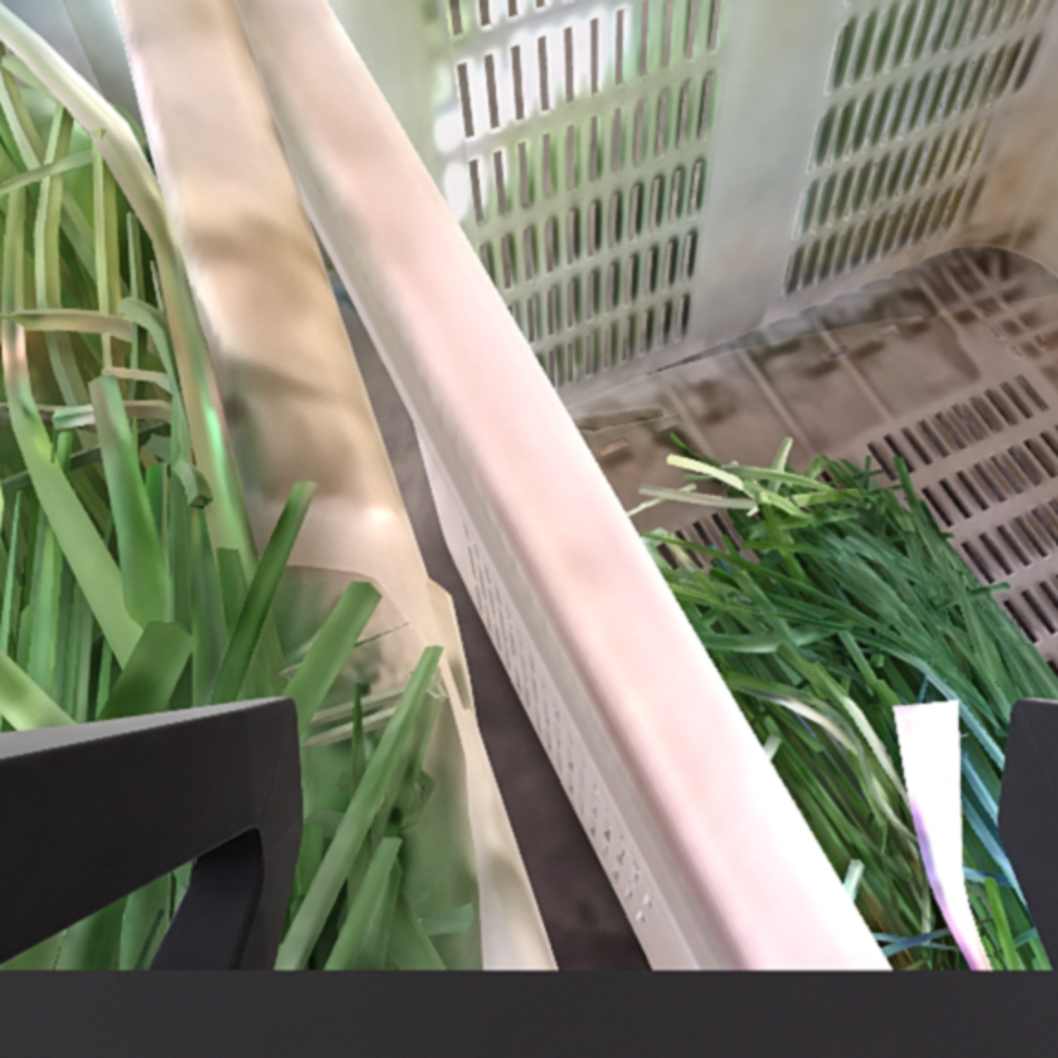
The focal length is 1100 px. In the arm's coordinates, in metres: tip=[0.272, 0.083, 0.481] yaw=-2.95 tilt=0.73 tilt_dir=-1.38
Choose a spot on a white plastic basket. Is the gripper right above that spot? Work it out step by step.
White plastic basket: at (713, 858)
Where the gripper would land: (570, 994)
Gap right in the picture ≈ 0.018 m
Gap up in the picture ≈ 0.004 m
Picture right, in the arm's axes = (cos(yaw), sin(yaw)) = (cos(-2.95), sin(-2.95)) = (-0.982, -0.190)
Picture up, in the arm's axes = (-sin(yaw), cos(yaw)) = (0.190, -0.982)
Move = gap right × picture right + gap up × picture up = 0.018 × (-0.982, -0.190) + 0.004 × (0.190, -0.982) = (-0.017, -0.007) m
Goal = tip + move = (0.272, 0.083) + (-0.017, -0.007) = (0.255, 0.076) m
Length of the move = √((-0.017)² + (-0.007)²) = 0.018 m
Lined up (within 0.02 m)? 0.018 < 0.02, so yes
